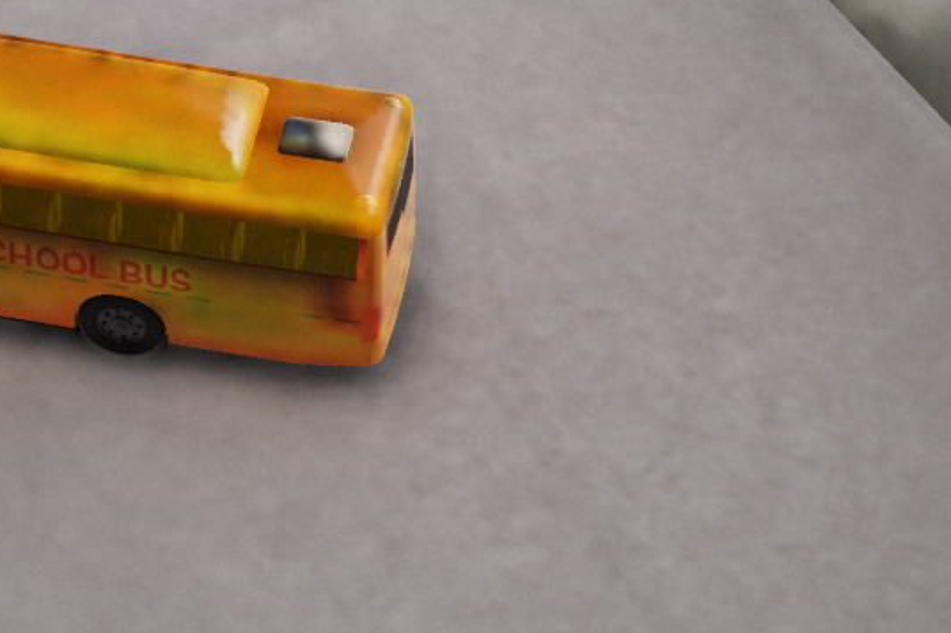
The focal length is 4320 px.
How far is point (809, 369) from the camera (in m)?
1.00
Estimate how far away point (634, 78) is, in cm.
107.0
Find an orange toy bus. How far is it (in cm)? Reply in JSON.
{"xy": [204, 167], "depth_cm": 96.0}
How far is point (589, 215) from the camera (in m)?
1.04
